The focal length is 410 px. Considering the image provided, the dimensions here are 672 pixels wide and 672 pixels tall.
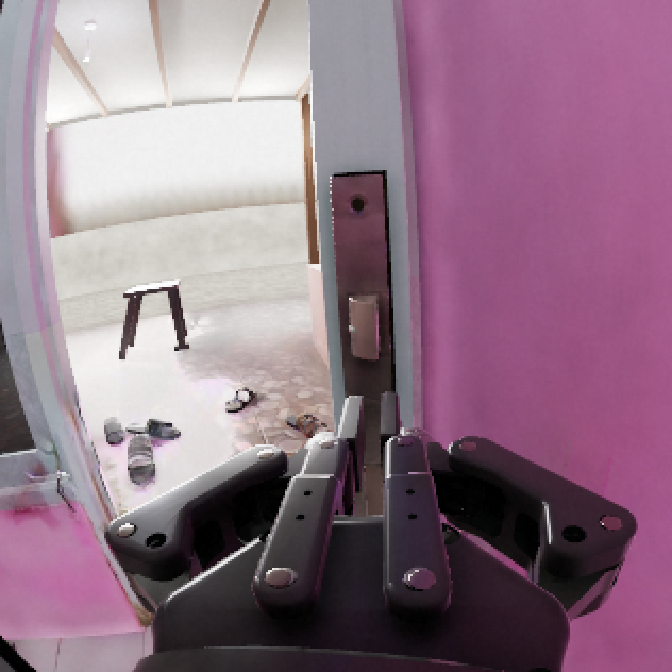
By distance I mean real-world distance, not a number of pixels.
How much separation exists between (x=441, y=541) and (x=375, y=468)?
4.53 inches

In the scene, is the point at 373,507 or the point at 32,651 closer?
the point at 373,507

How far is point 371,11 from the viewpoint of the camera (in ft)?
0.470

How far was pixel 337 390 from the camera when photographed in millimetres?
189

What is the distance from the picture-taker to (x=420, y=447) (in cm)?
11.5

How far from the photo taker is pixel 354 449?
130mm

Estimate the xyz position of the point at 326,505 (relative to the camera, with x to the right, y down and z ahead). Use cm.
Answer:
(-0.3, 3.8, 8.9)

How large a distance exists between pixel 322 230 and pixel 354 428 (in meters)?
0.084

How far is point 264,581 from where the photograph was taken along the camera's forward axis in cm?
6.6

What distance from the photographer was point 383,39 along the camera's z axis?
147 mm

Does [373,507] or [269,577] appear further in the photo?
[373,507]

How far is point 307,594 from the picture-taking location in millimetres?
64

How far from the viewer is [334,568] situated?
0.250 feet

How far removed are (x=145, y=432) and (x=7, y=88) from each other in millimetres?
1276

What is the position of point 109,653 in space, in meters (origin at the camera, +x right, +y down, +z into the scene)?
(-0.680, 0.892, 0.820)

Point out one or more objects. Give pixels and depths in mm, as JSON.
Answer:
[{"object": "slide sandal", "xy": [141, 468], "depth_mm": 1217}]

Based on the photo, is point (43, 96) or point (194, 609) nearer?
point (194, 609)
